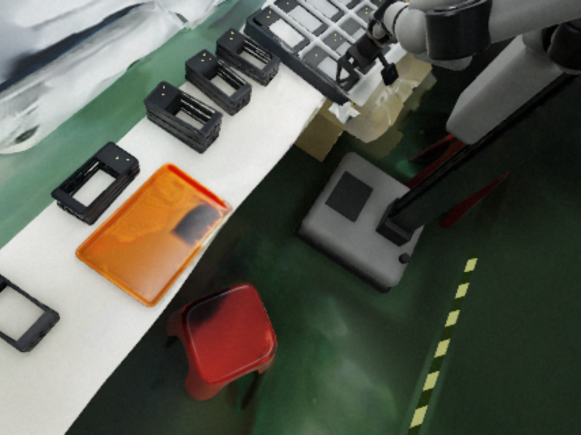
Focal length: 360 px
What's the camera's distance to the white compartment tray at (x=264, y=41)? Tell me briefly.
1027 millimeters, roughly.

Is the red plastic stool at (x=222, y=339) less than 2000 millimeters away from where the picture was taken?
yes

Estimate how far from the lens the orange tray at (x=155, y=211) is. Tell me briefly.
Around 787 millimeters.

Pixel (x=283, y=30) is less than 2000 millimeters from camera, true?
yes

